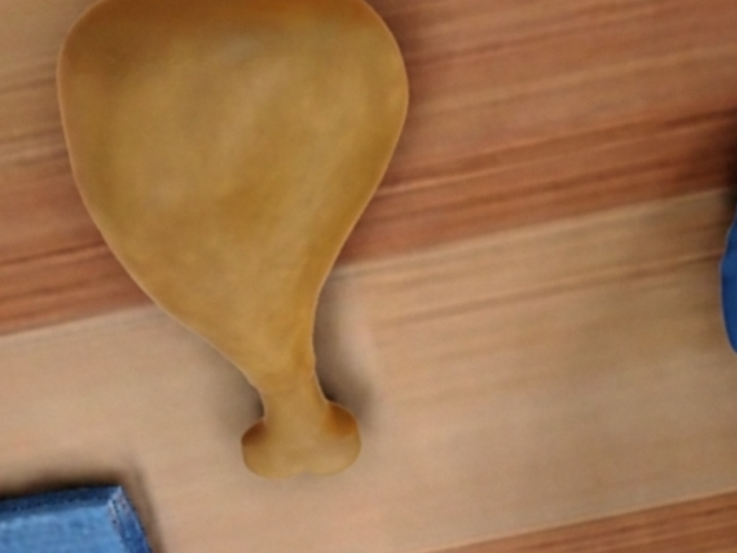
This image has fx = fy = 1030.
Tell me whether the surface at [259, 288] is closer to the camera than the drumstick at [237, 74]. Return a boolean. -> False
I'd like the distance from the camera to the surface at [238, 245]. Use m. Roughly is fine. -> I'd estimate 0.15 m.
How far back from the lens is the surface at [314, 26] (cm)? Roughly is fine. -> That's 14 cm.
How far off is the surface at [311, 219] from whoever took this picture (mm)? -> The surface at [311, 219] sits about 156 mm away.
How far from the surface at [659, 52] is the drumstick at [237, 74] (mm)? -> The distance is about 73 mm.
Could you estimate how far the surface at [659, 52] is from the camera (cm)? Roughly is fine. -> About 17 cm from the camera.
